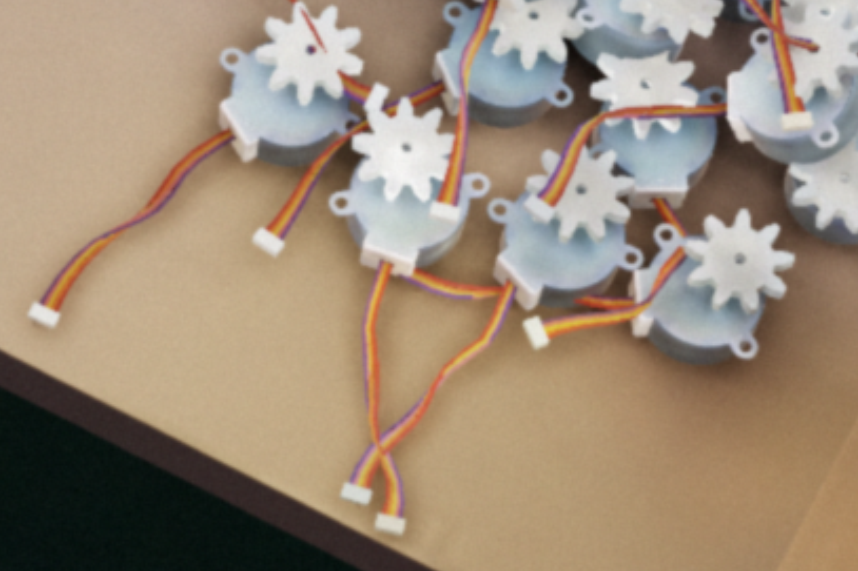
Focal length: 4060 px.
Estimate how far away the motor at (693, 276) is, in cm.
126.5
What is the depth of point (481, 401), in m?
1.25
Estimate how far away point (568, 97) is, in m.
1.27
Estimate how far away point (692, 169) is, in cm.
125.9
